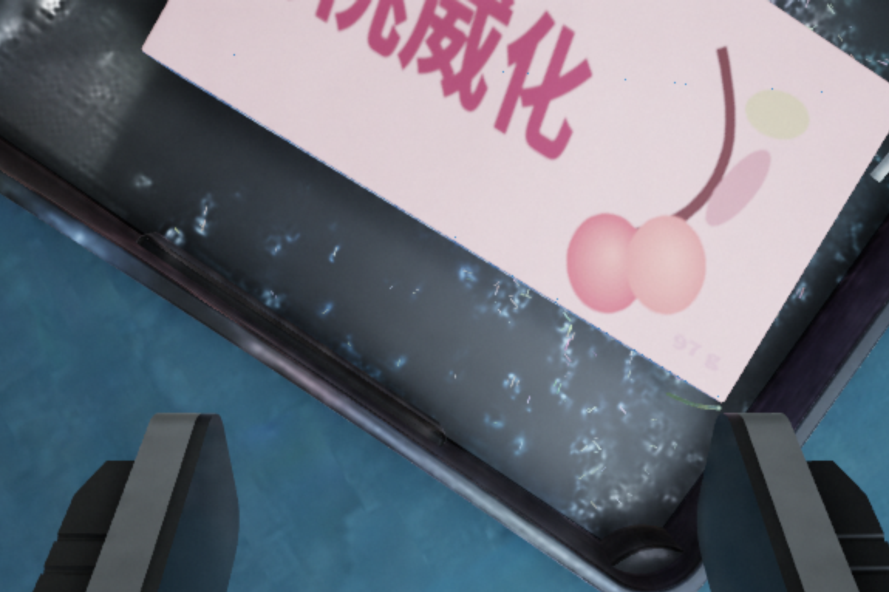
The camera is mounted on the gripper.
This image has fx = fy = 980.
Question: Does the hand's line of travel pass the spot at [424, 73] at a distance of 0.04m or less? Yes or no?
Answer: Yes

Question: What's the straight-line gap from fingertip to the spot at [5, 588]? Answer in a sentence.
Answer: It's 0.250m.

Question: How much lateral travel brings the tool tip in line with the spot at [61, 445]? Answer in a sentence.
Answer: It comes to 0.125m left.

Question: How far to go forward till I'm level with the spot at [424, 73]? Tell me briefly.
Answer: The spot at [424, 73]: 0.159m.

Question: What depth does the camera see the spot at [61, 445] at? Tell me briefly.
Answer: Approximately 0.306m.

